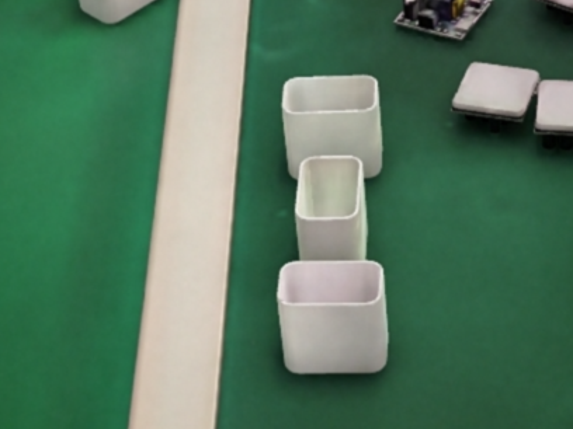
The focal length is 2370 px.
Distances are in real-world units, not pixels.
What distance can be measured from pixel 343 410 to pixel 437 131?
0.651 feet

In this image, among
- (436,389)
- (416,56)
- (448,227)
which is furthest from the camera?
(416,56)

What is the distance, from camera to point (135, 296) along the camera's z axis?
1097 mm

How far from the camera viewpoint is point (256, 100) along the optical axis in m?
1.205

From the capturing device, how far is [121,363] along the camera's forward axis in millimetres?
1063

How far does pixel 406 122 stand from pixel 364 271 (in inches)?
6.26

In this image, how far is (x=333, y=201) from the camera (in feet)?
3.647

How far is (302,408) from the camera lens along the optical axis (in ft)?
3.385

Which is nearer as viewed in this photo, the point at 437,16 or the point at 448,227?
the point at 448,227

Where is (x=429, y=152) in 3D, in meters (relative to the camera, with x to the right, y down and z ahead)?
(0.070, -0.031, 1.161)

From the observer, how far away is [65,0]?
128.7cm

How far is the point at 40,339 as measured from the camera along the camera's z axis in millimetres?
1079

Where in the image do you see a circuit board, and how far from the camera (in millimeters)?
[429,7], 1236 millimeters

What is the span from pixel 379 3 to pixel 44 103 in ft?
0.616

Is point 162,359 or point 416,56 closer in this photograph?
point 162,359

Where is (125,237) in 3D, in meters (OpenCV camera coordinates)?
(-0.077, 0.011, 1.130)

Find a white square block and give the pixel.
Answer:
(554,112)

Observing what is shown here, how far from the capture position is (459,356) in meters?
1.049

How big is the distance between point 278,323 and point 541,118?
0.564 ft
